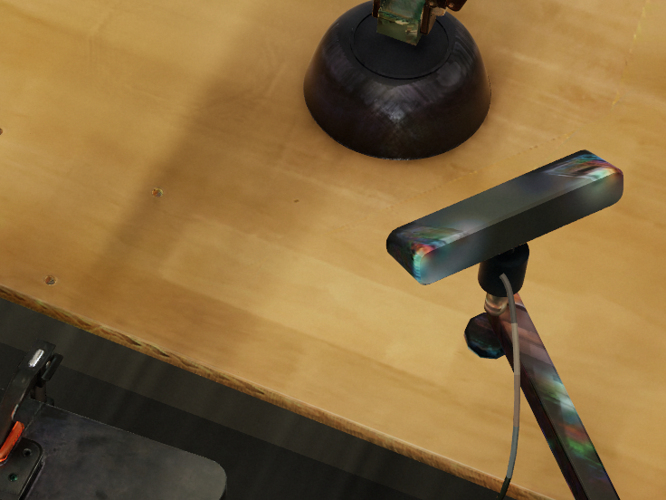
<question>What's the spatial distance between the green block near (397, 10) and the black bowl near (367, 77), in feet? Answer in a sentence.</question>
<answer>The vector from the green block near (397, 10) to the black bowl near (367, 77) has a length of 0.2 ft.</answer>
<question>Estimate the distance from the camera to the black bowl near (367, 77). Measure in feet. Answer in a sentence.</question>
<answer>The photo places the black bowl near (367, 77) at a depth of 7.0 ft.</answer>
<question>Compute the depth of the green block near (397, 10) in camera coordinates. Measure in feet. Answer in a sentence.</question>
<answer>The range from the camera to the green block near (397, 10) is 6.9 ft.</answer>
